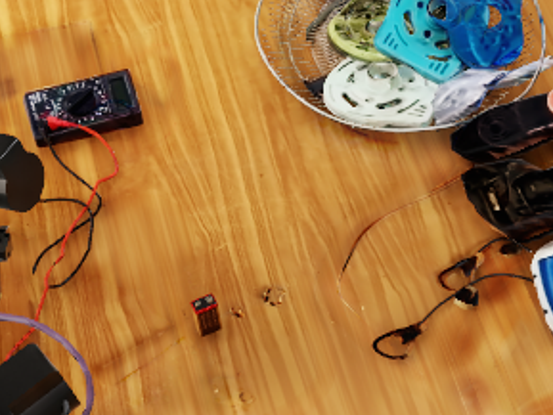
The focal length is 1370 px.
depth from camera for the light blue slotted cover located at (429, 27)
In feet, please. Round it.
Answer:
5 feet
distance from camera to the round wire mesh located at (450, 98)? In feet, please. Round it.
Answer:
5 feet
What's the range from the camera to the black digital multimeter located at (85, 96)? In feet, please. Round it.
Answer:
5 feet
